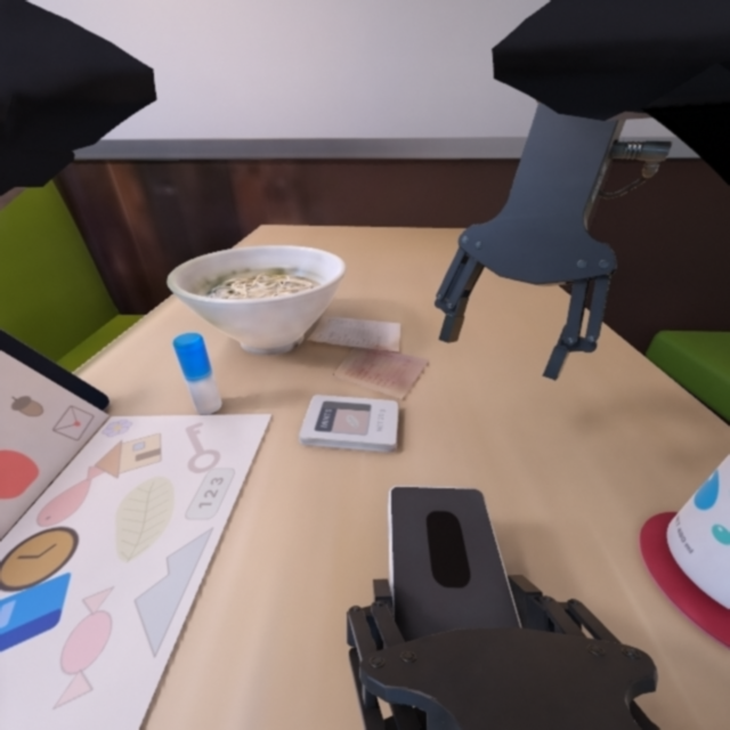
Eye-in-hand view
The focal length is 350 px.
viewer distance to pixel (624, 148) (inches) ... 7.2
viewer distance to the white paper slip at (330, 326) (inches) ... 19.8
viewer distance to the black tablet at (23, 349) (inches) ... 12.5
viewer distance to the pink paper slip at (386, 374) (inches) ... 15.9
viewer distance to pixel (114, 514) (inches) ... 10.0
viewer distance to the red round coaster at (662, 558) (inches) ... 8.9
